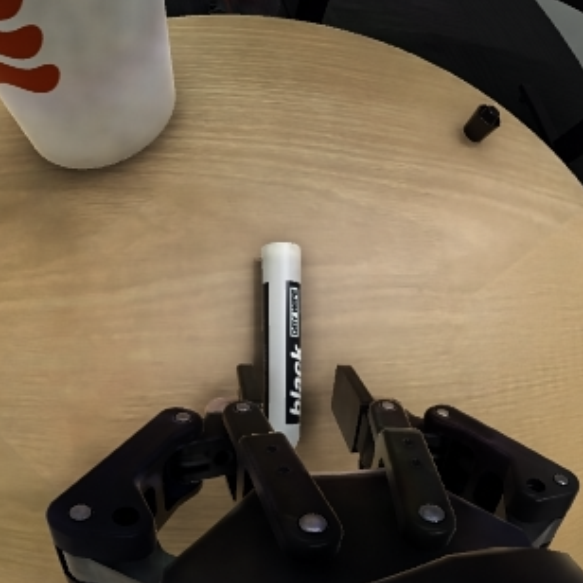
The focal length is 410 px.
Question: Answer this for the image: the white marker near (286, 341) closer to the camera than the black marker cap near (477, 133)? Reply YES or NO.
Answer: YES

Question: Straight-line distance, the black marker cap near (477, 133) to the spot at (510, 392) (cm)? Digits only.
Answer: 16.4

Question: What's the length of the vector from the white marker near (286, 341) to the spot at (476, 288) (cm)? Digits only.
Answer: 12.2

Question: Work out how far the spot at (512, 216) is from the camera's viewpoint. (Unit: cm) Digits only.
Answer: 24.0

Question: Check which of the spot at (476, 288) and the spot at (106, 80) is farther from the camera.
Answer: spot at (476, 288)

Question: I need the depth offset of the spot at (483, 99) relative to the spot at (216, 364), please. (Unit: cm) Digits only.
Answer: 7.9

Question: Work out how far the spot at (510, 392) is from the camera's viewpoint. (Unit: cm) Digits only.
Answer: 21.1

